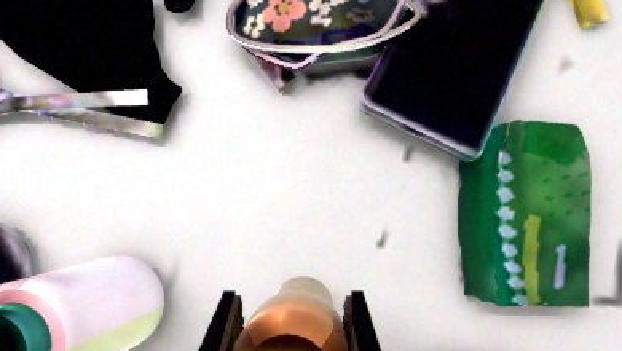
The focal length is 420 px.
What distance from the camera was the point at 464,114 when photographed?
0.831ft

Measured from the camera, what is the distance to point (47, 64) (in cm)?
27.0

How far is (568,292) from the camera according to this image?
0.235m

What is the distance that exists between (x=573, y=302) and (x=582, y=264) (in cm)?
2.2

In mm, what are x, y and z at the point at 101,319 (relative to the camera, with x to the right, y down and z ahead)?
(-93, 65, 184)

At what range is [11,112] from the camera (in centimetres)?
26.5

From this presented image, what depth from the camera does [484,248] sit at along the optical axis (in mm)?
245

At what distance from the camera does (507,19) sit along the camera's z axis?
26.7cm

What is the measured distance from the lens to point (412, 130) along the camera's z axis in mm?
250

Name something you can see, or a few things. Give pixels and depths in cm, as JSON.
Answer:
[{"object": "black phone", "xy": [466, 34], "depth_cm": 26.3}, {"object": "green packet", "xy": [517, 265], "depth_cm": 23.6}]

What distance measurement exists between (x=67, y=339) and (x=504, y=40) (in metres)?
0.280

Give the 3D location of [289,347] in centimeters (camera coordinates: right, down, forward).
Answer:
(-0.6, 4.7, 11.3)

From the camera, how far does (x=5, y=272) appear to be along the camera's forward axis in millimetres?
236

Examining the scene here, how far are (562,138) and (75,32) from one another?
11.75 inches
